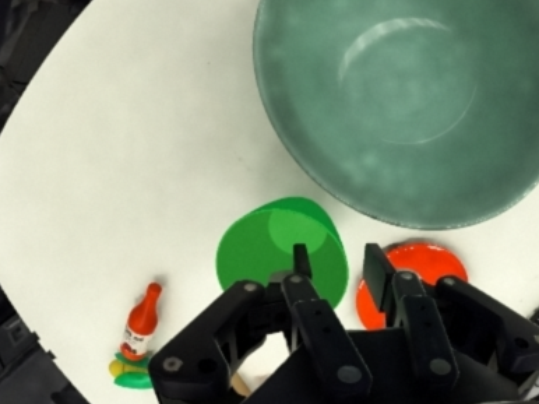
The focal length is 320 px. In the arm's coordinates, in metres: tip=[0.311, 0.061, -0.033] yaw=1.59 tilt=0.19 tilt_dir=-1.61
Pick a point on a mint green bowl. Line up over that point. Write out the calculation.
Mint green bowl: at (407, 24)
Where the gripper would land: (336, 235)
Gap right in the picture ≈ 0.049 m
Gap up in the picture ≈ 0.143 m
Picture right, in the arm's axes = (cos(yaw), sin(yaw)) = (cos(1.59), sin(1.59)) = (-0.019, 1.000)
Picture up, in the arm's axes = (-sin(yaw), cos(yaw)) = (-1.000, -0.019)
Move = gap right × picture right + gap up × picture up = 0.049 × (-0.019, 1.000) + 0.143 × (-1.000, -0.019) = (-0.144, 0.046) m
Goal = tip + move = (0.311, 0.061) + (-0.144, 0.046) = (0.167, 0.107) m
Length of the move = √((-0.144)² + 0.046²) = 0.151 m
Lined up already (within 0.02 m)? 0.151 ≥ 0.02, so no
